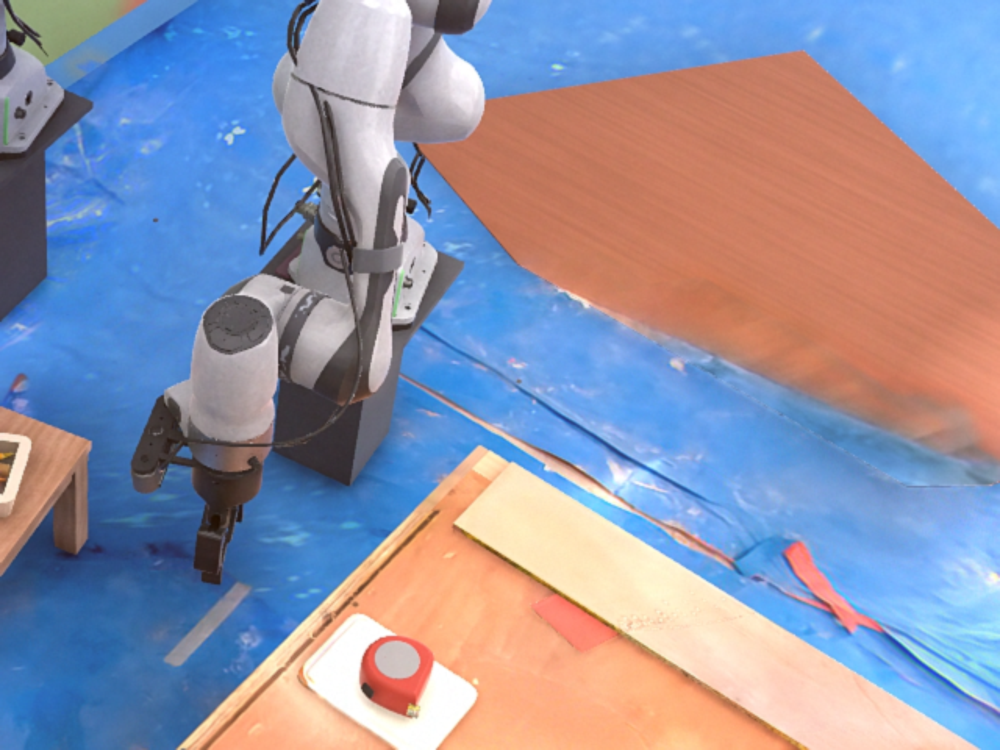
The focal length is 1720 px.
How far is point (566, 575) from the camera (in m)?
2.061
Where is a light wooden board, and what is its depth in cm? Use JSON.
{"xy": [557, 527], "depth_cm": 211.2}
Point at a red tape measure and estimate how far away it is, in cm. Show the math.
Location: (400, 660)
Edges: (383, 707), (405, 636)
Size in the image = √((405 - 383)² + (707 - 636)²) = 74 px
Actual size ≈ 8.1 cm
Depth = focal length · actual size / size in the image = 1720 · 8.1 / 74 = 188.3 cm
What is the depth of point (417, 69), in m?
1.978
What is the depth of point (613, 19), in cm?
355.3
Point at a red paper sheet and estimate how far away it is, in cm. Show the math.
Location: (566, 624)
Edges: (535, 602), (600, 643)
Size in the image = √((600 - 535)² + (643 - 602)²) = 77 px
Actual size ≈ 9.1 cm
Depth = focal length · actual size / size in the image = 1720 · 9.1 / 77 = 203.3 cm
